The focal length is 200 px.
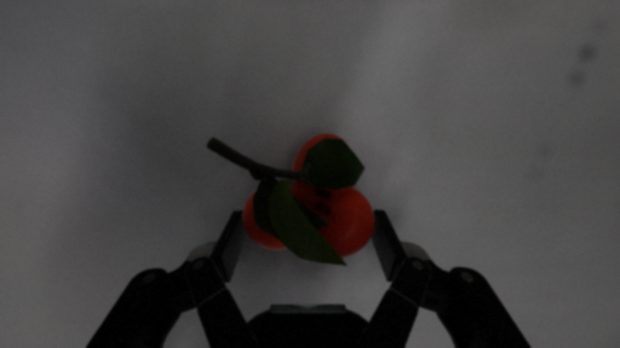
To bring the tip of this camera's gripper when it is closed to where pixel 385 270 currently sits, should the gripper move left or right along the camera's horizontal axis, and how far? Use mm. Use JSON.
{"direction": "right", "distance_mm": 43}

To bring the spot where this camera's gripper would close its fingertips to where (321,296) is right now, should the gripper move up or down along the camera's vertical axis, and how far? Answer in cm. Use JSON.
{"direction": "down", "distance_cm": 7.2}

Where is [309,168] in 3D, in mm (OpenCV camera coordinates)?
(0, -3, 97)

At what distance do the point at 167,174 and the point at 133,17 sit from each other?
11.4 cm

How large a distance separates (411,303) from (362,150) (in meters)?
0.100

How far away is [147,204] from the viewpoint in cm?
15.6

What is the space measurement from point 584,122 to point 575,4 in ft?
0.268

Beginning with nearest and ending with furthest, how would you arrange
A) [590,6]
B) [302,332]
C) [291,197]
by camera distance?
[302,332], [291,197], [590,6]

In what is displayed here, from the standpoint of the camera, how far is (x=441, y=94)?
14.7cm

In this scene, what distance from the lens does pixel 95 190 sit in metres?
0.156

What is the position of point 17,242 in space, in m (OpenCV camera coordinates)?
(-0.230, 0.054, 0.160)

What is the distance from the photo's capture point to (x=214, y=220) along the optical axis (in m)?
0.157

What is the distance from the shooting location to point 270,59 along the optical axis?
0.479 feet

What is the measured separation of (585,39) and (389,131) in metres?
0.148

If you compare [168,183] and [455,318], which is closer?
[455,318]

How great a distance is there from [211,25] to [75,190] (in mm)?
161

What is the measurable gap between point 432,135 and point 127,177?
0.231 metres

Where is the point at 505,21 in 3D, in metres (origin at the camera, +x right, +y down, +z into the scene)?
(0.136, -0.107, 0.142)

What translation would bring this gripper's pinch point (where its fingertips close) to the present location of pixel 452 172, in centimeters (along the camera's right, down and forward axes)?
(10.7, -2.7, 0.1)

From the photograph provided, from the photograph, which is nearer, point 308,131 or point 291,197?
point 291,197

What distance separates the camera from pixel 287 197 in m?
0.092

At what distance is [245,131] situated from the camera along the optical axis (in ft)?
0.494

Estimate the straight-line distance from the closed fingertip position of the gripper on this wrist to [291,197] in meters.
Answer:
0.060

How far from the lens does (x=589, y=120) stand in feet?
0.482

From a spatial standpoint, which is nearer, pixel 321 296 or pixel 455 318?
pixel 455 318

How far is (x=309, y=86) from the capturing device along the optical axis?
14.7 centimetres

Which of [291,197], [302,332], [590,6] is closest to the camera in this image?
[302,332]
